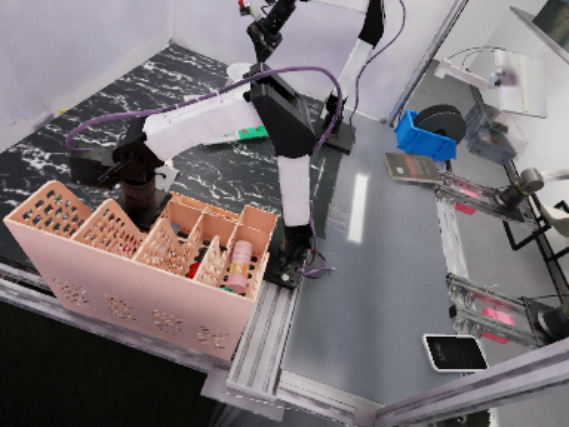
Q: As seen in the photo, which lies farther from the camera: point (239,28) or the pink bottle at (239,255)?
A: point (239,28)
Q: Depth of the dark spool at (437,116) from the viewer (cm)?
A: around 116.5 cm
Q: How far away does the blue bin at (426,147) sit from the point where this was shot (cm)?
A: around 125.7 cm
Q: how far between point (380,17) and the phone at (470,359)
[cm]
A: around 92.6 cm
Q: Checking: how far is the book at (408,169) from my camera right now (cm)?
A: around 114.7 cm
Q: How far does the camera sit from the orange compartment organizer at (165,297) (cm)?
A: around 44.1 cm
